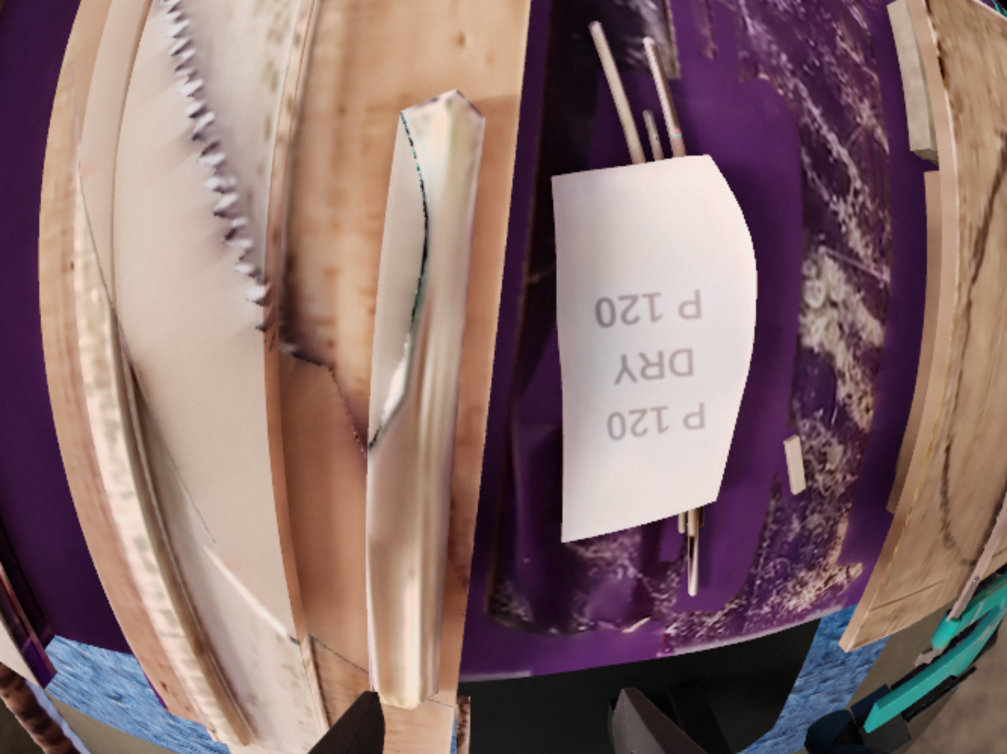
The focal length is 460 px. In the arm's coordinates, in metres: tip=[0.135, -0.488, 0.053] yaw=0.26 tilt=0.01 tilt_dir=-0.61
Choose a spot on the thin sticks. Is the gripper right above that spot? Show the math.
Thin sticks: at (634, 135)
Spot straight below the gripper: (492, 555)
Offset right in the picture ≈ 0.039 m
Offset up in the picture ≈ 0.131 m
Picture right, in the arm's axes = (cos(yaw), sin(yaw)) = (cos(0.26), sin(0.26)) = (0.966, 0.257)
Picture up, in the arm's axes = (-sin(yaw), cos(yaw)) = (-0.257, 0.966)
Move = offset right × picture right + offset up × picture up = 0.039 × (0.966, 0.257) + 0.131 × (-0.257, 0.966) = (0.004, 0.137) m
New position = tip + move = (0.135, -0.488) + (0.004, 0.137) = (0.139, -0.351) m
Length of the move = √(0.004² + 0.137²) = 0.137 m
Lined up (within 0.02 m)? 0.137 ≥ 0.02, so no
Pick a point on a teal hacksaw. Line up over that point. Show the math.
Teal hacksaw: at (926, 676)
Spot straight below the gripper: (492, 555)
Offset right in the picture ≈ 0.235 m
Offset up in the picture ≈ -0.084 m
Picture right, in the arm's axes = (cos(yaw), sin(yaw)) = (cos(0.26), sin(0.26)) = (0.966, 0.257)
Picture up, in the arm's axes = (-sin(yaw), cos(yaw)) = (-0.257, 0.966)
Move = offset right × picture right + offset up × picture up = 0.235 × (0.966, 0.257) + (-0.084) × (-0.257, 0.966) = (0.249, -0.021) m
New position = tip + move = (0.135, -0.488) + (0.249, -0.021) = (0.384, -0.509) m
Length of the move = √(0.249² + (-0.021)²) = 0.250 m
Lined up to begin with (within 0.02 m)? 0.250 ≥ 0.02, so no
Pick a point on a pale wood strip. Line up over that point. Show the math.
Pale wood strip: at (428, 268)
Spot straight below the gripper: (492, 555)
Offset right in the picture ≈ -0.015 m
Offset up in the picture ≈ 0.091 m
Picture right, in the arm's axes = (cos(yaw), sin(yaw)) = (cos(0.26), sin(0.26)) = (0.966, 0.257)
Picture up, in the arm's axes = (-sin(yaw), cos(yaw)) = (-0.257, 0.966)
Move = offset right × picture right + offset up × picture up = -0.015 × (0.966, 0.257) + 0.091 × (-0.257, 0.966) = (-0.038, 0.084) m
New position = tip + move = (0.135, -0.488) + (-0.038, 0.084) = (0.097, -0.404) m
Length of the move = √((-0.038)² + 0.084²) = 0.092 m
Lined up to begin with (within 0.02 m)? 0.092 ≥ 0.02, so no
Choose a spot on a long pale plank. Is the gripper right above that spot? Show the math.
Long pale plank: at (195, 127)
Spot straight below the gripper: (492, 555)
Offset right in the picture ≈ -0.077 m
Offset up in the picture ≈ 0.135 m
Picture right, in the arm's axes = (cos(yaw), sin(yaw)) = (cos(0.26), sin(0.26)) = (0.966, 0.257)
Picture up, in the arm's axes = (-sin(yaw), cos(yaw)) = (-0.257, 0.966)
Move = offset right × picture right + offset up × picture up = -0.077 × (0.966, 0.257) + 0.135 × (-0.257, 0.966) = (-0.109, 0.111) m
New position = tip + move = (0.135, -0.488) + (-0.109, 0.111) = (0.026, -0.377) m
Length of the move = √((-0.109)² + 0.111²) = 0.156 m
Lined up (within 0.02 m)? 0.156 ≥ 0.02, so no
